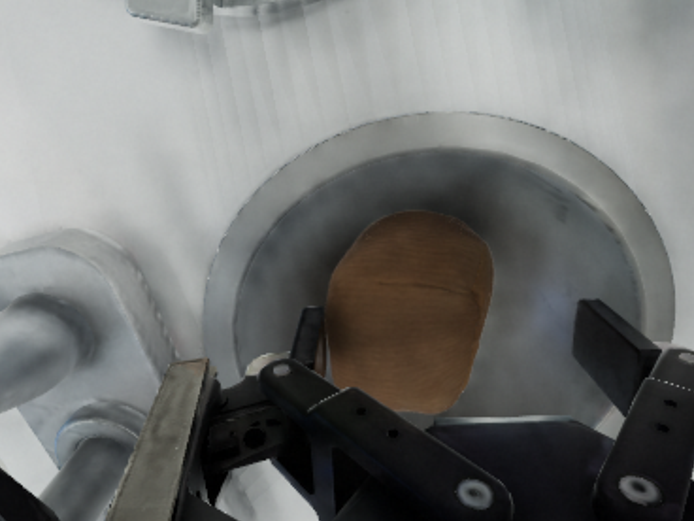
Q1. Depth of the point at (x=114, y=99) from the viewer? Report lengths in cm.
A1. The point at (x=114, y=99) sits about 14.0 cm away.

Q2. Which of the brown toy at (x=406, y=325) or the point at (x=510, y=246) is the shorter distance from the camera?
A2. The brown toy at (x=406, y=325) is closest.

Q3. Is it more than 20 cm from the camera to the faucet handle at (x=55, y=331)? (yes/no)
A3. No.

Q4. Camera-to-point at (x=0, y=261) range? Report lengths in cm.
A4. Its depth is about 14.6 cm.

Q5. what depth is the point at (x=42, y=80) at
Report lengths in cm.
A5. I'd say 14.0 cm.

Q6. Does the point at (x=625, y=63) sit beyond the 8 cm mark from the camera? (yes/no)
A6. Yes.

